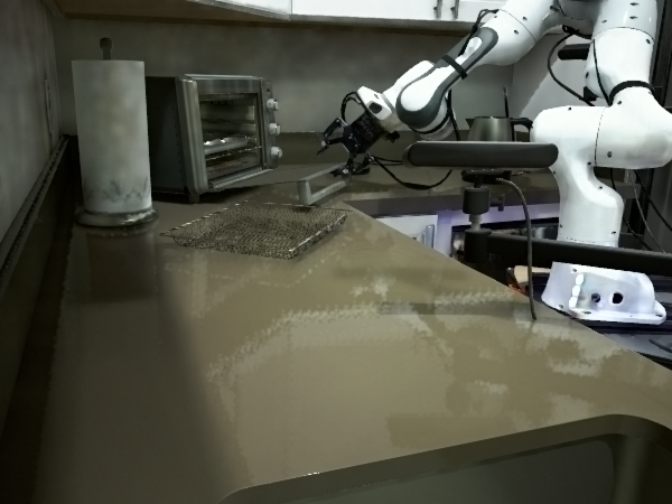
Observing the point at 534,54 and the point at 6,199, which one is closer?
the point at 6,199

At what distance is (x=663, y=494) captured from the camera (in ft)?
1.744

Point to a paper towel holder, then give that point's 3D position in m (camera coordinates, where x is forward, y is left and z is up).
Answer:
[100,221], at (1.114, 0.448, 0.059)

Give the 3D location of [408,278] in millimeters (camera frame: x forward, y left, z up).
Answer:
(877, -105, -38)

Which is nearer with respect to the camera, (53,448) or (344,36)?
(53,448)

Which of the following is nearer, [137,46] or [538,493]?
[538,493]

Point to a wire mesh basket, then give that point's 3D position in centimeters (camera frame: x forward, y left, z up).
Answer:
(325, 231), at (105.0, 1.9, 3.6)

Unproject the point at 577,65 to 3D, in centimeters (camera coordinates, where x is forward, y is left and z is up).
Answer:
(193.6, -76.4, 59.2)

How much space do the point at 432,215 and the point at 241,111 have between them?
58.6 cm

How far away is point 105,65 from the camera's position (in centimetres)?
104.8

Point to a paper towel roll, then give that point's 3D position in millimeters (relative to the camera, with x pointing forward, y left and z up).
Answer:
(112,93), at (1064, 405, 288)

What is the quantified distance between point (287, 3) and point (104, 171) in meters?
0.742

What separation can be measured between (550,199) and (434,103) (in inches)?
21.91

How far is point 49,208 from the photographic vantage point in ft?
3.332

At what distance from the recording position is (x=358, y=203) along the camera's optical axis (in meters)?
1.443

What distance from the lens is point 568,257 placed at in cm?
71.0

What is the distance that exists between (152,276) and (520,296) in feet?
1.684

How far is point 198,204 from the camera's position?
1343 millimetres

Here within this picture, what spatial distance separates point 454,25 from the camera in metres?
1.796

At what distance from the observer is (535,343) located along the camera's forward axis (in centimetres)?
67.2
